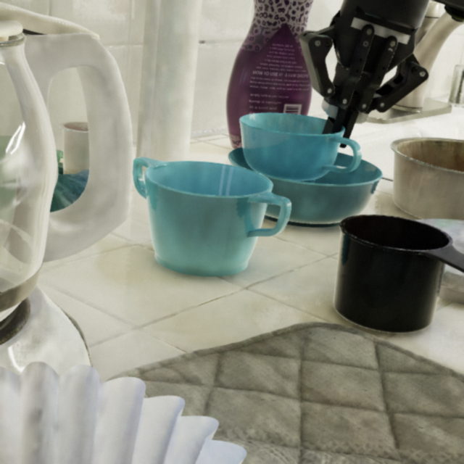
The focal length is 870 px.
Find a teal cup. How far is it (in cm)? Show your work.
Position in the image: (301, 135)
Endpoints: (242, 140), (361, 155)
Size in the image = √((361 − 242)² + (155 − 140)²) = 120 px
Real size ≈ 11.2 cm
Depth = focal length × real size ÷ size in the image = 870 × 11.2 ÷ 120 = 81.2 cm
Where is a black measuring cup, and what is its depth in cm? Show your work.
Position in the image: (391, 283)
Endpoints: (336, 269), (442, 278)
Size in the image = √((442 − 336)² + (278 − 269)²) = 106 px
Real size ≈ 7.1 cm
Depth = focal length × real size ÷ size in the image = 870 × 7.1 ÷ 106 = 58.3 cm
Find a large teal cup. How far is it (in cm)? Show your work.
Position in the image: (216, 237)
Endpoints: (148, 214), (286, 225)
Size in the image = √((286 − 148)² + (225 − 214)²) = 138 px
Real size ≈ 10.4 cm
Depth = focal length × real size ÷ size in the image = 870 × 10.4 ÷ 138 = 65.6 cm
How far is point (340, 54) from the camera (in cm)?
80.4
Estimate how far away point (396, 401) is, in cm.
47.7
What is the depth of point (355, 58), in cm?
79.8
